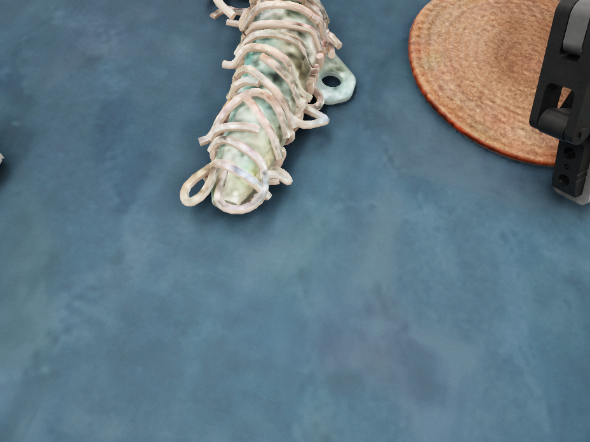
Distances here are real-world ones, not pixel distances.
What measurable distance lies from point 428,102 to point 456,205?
7.1cm

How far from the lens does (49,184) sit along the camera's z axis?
0.250 metres

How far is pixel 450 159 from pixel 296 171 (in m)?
0.089

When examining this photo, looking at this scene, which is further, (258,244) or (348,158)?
(348,158)

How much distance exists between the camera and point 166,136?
26.9 centimetres

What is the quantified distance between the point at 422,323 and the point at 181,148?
0.155m

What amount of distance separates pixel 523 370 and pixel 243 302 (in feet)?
0.435

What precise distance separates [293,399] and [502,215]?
0.146 metres

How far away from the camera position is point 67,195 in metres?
0.248

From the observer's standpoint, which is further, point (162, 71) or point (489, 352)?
point (162, 71)

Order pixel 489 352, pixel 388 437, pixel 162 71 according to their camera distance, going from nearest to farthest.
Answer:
pixel 388 437 → pixel 489 352 → pixel 162 71

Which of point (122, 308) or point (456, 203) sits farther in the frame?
point (456, 203)

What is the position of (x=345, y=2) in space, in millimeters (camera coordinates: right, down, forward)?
(35, -149, 333)

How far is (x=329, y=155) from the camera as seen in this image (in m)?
0.270

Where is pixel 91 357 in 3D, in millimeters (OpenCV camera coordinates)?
(-88, 59, 211)

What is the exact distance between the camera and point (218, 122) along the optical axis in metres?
0.248

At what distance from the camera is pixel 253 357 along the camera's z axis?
0.215 meters

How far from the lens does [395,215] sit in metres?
0.255

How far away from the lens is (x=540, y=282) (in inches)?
9.51

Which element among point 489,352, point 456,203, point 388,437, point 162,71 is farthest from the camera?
point 162,71

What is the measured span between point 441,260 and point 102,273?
0.541ft

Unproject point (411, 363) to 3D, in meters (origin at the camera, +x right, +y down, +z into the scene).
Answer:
(0.053, 0.064, 0.218)

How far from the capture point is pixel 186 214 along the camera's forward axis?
247 mm
